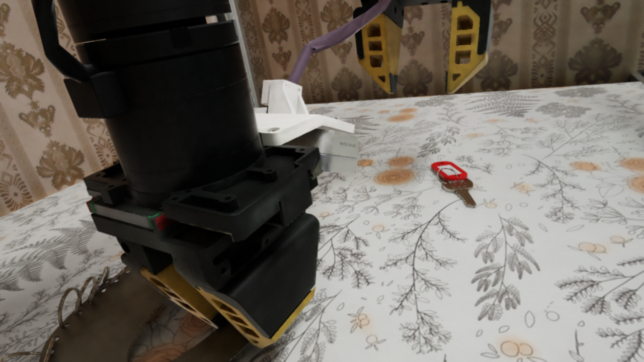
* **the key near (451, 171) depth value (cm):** 35.6
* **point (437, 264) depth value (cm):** 24.1
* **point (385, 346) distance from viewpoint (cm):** 19.0
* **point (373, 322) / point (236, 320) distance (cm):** 7.6
